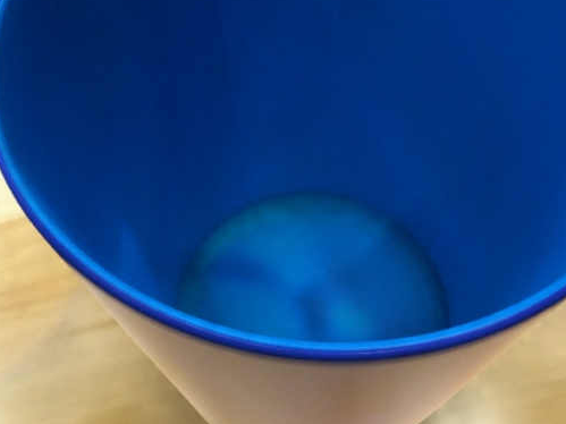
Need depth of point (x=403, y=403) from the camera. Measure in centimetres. 9.9 cm.
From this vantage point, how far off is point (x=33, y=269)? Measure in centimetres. 18.3 cm.
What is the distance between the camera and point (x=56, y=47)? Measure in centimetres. 10.8 cm.
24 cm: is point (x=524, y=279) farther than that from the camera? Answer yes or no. No.
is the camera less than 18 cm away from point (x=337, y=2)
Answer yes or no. Yes.
